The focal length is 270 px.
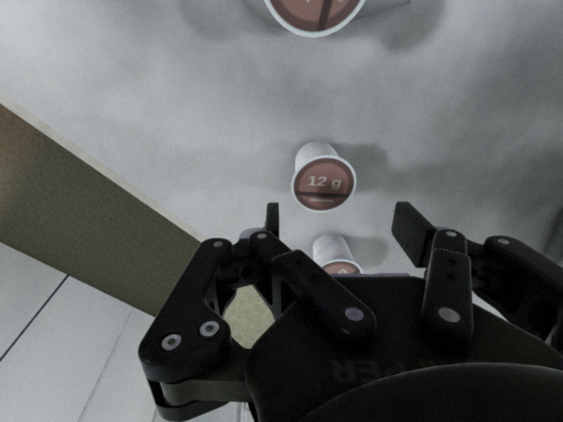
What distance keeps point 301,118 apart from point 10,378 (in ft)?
4.843

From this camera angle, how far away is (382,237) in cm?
29.3

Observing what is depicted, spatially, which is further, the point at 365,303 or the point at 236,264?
the point at 236,264

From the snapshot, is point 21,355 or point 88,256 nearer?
point 21,355

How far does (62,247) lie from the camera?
1.271 metres

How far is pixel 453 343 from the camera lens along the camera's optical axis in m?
0.070

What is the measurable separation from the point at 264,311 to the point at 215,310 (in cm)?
158.0

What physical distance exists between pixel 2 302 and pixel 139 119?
1449mm

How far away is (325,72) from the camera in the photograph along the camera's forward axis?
7.89 inches

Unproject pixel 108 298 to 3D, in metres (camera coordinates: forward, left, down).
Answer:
(1.449, 0.917, 0.465)

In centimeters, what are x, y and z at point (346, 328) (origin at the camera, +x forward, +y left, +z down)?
(7.1, -1.7, 3.1)

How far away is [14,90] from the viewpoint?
20.2cm

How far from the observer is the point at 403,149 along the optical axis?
0.236m

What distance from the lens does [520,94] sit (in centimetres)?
21.3

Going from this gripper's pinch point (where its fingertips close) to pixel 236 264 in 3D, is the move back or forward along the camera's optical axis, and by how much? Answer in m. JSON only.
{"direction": "back", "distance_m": 0.058}

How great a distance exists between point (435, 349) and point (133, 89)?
238mm

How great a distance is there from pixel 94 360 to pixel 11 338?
1.065 feet

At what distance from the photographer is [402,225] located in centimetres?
15.4

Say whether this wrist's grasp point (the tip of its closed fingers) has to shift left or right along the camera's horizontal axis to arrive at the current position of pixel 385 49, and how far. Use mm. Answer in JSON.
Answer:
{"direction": "right", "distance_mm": 40}

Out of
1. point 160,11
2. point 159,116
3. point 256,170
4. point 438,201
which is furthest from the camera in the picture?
point 438,201

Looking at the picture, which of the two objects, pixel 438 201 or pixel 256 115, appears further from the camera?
pixel 438 201

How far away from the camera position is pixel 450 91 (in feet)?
0.691

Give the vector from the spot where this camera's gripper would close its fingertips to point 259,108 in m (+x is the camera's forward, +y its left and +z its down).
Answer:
(0.040, 0.051, -0.081)

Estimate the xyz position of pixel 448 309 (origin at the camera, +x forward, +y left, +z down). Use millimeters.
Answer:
(76, -46, 27)

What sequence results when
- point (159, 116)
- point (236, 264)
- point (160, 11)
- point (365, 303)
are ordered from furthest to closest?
point (159, 116)
point (160, 11)
point (236, 264)
point (365, 303)

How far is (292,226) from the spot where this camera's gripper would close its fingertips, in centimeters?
11.1
